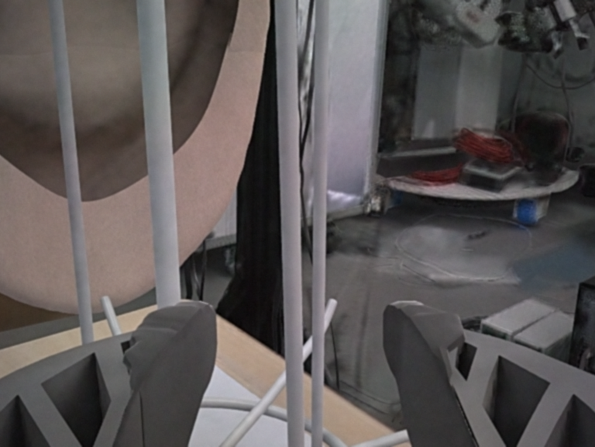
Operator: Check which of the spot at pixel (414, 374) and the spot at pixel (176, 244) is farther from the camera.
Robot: The spot at pixel (176, 244)
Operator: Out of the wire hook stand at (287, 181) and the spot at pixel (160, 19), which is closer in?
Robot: The wire hook stand at (287, 181)
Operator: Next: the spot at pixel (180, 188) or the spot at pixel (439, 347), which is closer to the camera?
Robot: The spot at pixel (439, 347)
